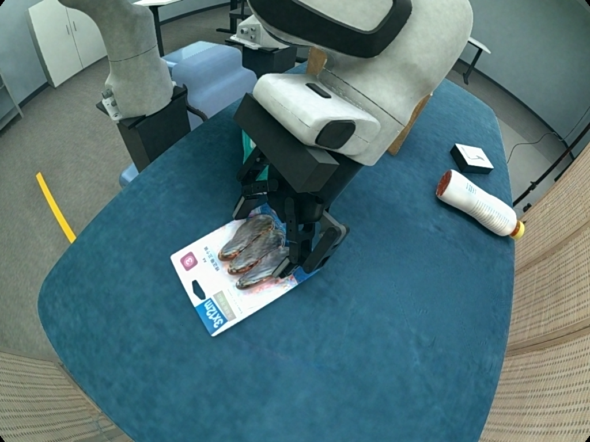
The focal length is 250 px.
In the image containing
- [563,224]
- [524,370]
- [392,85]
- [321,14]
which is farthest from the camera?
[563,224]

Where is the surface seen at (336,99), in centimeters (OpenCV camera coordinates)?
(2.9, -8.4, 15.8)

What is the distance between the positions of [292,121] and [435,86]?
0.123 m

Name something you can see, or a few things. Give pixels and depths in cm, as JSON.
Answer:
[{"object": "dark pole", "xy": [561, 158], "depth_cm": 60.3}, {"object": "white bottle", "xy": [499, 223], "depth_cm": 36.5}]

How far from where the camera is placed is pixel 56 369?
1.936 feet

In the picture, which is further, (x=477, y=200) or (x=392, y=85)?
(x=477, y=200)

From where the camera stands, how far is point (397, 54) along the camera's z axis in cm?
13.6

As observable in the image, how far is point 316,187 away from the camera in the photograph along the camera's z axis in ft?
0.557

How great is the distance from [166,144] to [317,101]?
530 mm

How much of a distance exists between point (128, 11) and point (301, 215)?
466 mm

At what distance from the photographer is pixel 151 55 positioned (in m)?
0.370

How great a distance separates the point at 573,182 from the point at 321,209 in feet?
4.936

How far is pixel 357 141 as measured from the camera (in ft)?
0.564

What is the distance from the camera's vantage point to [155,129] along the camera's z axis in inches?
19.16

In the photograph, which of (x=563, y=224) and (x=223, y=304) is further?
(x=563, y=224)

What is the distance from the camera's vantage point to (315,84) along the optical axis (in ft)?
0.528

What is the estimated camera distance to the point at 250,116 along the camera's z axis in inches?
6.94

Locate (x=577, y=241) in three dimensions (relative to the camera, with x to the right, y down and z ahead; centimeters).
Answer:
(117.6, 8.5, 56.5)
